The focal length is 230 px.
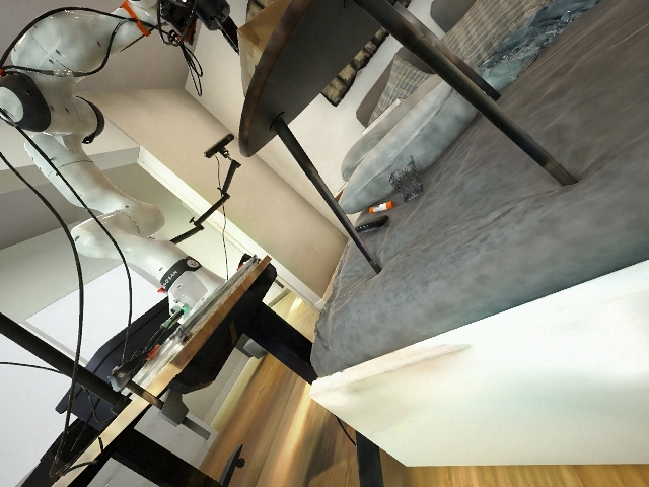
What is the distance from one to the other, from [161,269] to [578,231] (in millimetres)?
922

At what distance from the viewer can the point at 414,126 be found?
88.2 centimetres

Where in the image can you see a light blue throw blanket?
(503,68)

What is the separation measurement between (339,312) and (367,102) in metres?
2.07

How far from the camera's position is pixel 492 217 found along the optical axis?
0.45m

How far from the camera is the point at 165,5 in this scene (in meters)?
0.47

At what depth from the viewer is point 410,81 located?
1609 millimetres

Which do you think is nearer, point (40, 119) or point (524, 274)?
point (524, 274)

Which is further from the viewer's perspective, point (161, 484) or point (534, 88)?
point (161, 484)

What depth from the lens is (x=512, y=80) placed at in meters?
0.79

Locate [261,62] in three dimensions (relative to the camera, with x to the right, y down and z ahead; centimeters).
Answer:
(-10.5, -30.1, 38.7)

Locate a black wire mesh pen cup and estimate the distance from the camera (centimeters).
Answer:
(415, 194), 88.4 centimeters

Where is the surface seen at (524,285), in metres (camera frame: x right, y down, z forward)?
(0.316, 0.066, 0.368)

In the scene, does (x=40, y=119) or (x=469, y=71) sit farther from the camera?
(x=469, y=71)

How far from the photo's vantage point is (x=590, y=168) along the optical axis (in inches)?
14.21

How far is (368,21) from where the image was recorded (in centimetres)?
61.2

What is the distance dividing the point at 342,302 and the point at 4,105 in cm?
91.3

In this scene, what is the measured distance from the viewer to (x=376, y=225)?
854 millimetres

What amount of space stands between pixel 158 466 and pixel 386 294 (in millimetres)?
1428
